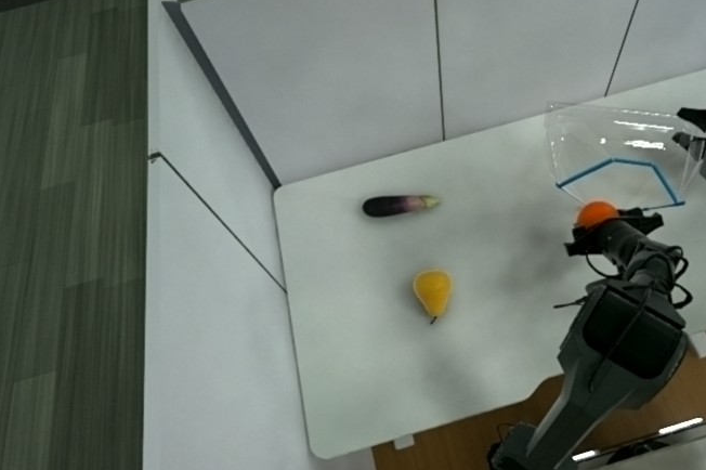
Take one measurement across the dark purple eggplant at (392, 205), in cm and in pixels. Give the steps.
Actual size ≈ 16.1 cm
Endpoints: (361, 208), (436, 203)
Size in the image = √((436 − 361)² + (208 − 203)²) = 75 px
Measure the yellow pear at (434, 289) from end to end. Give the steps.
Actual size ≈ 7.9 cm
Endpoints: (426, 271), (443, 308)
Size in the image = √((443 − 426)² + (308 − 271)²) = 41 px
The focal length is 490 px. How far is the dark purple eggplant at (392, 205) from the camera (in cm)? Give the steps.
Depth = focal length × actual size ÷ size in the image = 490 × 16.1 ÷ 75 = 105.2 cm
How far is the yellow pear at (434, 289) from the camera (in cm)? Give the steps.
Depth = focal length × actual size ÷ size in the image = 490 × 7.9 ÷ 41 = 94.4 cm
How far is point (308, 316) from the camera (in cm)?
99.1
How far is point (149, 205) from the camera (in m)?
0.579
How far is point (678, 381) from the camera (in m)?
1.551
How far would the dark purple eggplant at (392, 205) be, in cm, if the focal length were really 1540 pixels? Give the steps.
Depth = focal length × actual size ÷ size in the image = 1540 × 16.1 ÷ 75 = 330.6 cm
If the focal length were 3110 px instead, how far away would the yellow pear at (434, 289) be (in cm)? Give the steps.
Depth = focal length × actual size ÷ size in the image = 3110 × 7.9 ÷ 41 = 599.2 cm
